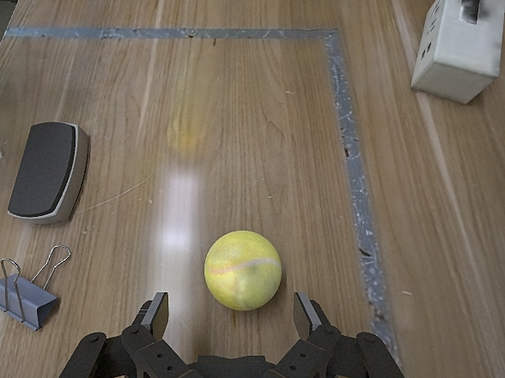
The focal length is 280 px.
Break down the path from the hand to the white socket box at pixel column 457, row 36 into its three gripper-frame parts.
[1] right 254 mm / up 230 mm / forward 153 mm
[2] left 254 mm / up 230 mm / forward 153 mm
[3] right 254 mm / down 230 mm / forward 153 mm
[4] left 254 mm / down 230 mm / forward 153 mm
1

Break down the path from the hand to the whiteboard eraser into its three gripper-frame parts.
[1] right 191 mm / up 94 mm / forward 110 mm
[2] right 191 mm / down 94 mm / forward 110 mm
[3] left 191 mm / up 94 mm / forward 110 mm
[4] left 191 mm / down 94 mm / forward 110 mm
3

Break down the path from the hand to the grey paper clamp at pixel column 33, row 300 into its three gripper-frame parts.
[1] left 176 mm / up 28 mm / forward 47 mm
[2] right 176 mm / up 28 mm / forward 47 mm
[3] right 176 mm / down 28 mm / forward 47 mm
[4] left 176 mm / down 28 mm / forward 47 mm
4

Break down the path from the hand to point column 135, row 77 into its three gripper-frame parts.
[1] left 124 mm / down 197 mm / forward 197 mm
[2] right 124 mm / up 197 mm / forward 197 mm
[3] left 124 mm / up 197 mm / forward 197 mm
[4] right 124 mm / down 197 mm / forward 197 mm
3

